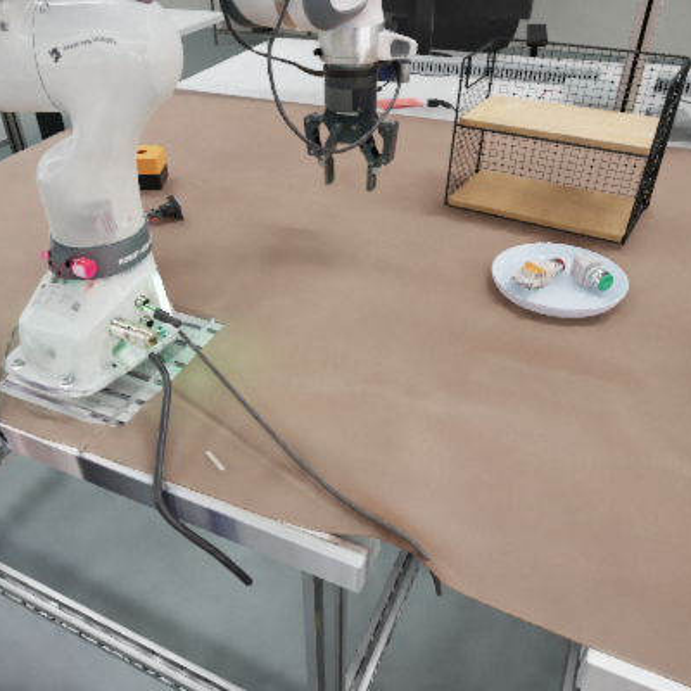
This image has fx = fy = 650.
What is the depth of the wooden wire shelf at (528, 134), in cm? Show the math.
Physical size: about 34.0 cm
Endpoints: (454, 125), (664, 151)
Size in pixels = sqrt((664 - 454)^2 + (151 - 125)^2) = 212 px
Depth = focal length * physical size / size in pixels = 650 * 34.0 / 212 = 104.2 cm
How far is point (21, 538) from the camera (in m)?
1.537
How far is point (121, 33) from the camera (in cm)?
61.9
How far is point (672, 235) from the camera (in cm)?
106.1
